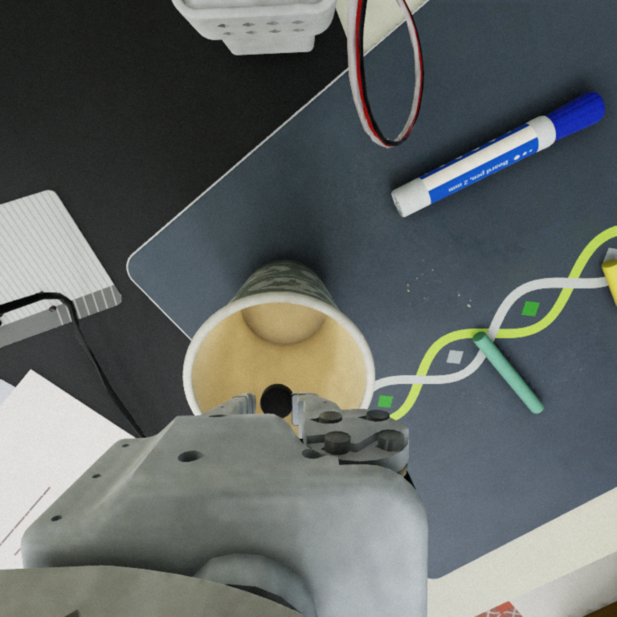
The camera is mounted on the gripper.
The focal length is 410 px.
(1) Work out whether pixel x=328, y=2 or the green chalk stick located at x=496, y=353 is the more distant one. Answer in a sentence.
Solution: The green chalk stick located at x=496, y=353 is the more distant one.
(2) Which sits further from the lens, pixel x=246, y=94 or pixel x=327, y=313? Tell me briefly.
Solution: Farther: pixel x=246, y=94
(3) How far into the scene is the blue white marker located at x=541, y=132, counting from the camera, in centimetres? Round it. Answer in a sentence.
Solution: I'd estimate 22 centimetres.
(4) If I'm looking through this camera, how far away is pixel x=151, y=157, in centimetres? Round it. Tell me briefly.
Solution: 24 centimetres, roughly.
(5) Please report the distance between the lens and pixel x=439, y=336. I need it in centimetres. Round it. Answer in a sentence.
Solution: I'd estimate 28 centimetres.
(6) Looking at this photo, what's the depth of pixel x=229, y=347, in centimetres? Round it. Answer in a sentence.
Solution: I'd estimate 23 centimetres.
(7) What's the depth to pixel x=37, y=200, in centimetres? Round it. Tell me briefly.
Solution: 24 centimetres.
